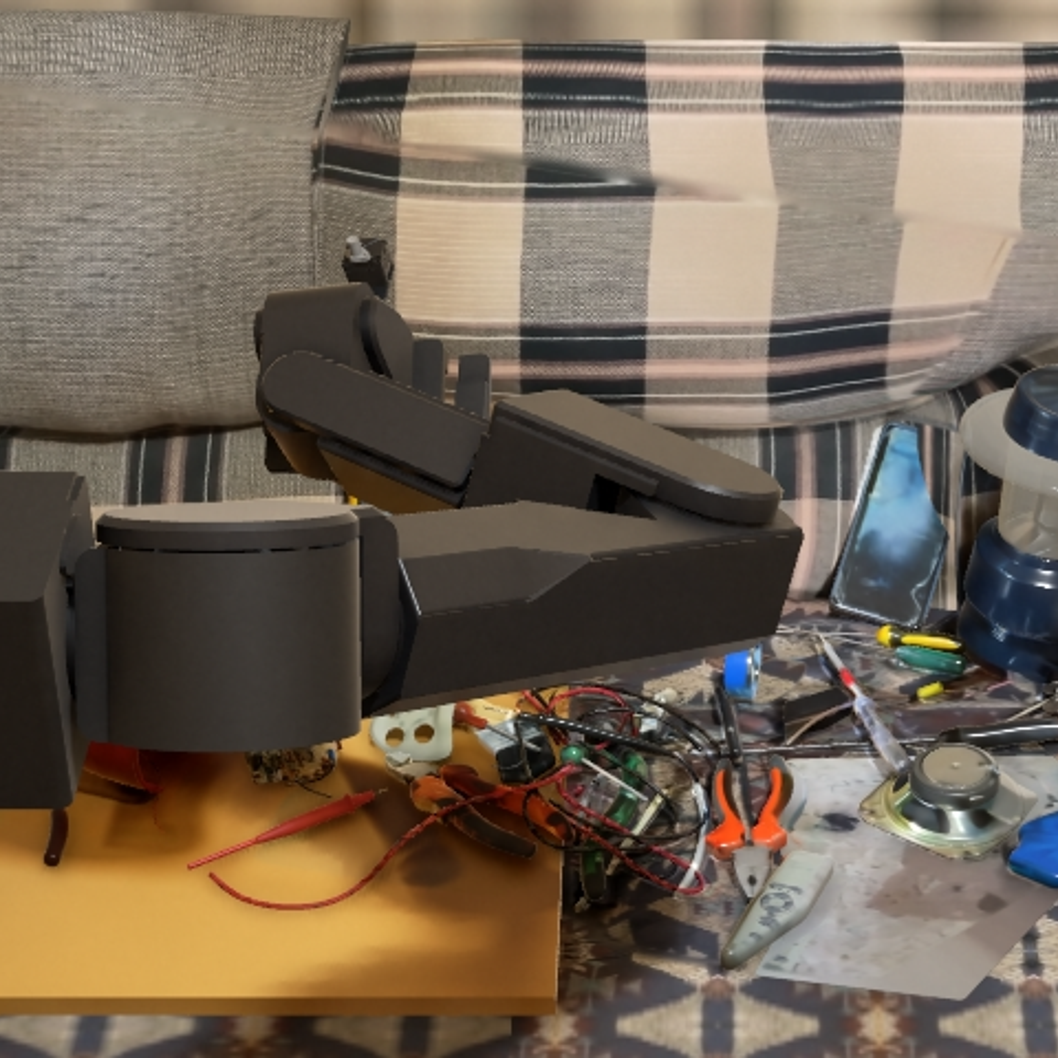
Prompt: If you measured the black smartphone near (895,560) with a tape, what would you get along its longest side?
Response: 13 cm

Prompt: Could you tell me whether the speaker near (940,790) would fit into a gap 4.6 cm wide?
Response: no

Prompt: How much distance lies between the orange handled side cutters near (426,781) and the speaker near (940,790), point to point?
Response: 36 cm

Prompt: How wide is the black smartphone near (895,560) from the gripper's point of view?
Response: 7 cm

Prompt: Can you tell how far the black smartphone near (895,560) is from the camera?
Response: 238 cm

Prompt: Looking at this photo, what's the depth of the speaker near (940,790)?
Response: 215 cm

